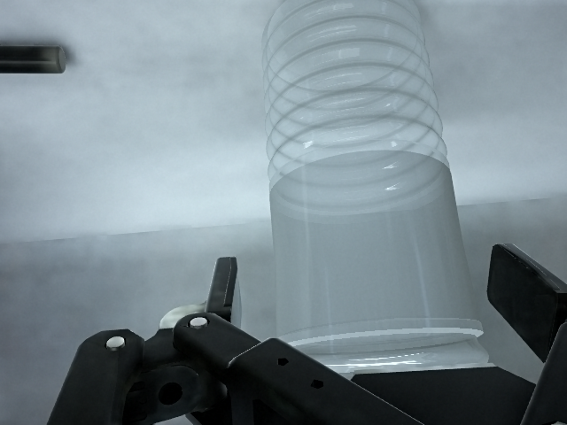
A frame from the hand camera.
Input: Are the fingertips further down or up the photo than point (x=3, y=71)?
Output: Down.
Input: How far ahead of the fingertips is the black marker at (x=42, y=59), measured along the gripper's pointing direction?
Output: Around 55 mm.
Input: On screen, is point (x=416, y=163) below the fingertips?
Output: No.
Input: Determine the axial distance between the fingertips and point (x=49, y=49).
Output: Around 57 mm.
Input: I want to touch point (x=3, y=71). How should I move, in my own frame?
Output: Left: 143 mm, up: 63 mm, forward: 56 mm.
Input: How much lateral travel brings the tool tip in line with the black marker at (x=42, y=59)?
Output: Left: 126 mm.
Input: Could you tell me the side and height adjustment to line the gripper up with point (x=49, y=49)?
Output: Left: 123 mm, up: 72 mm.
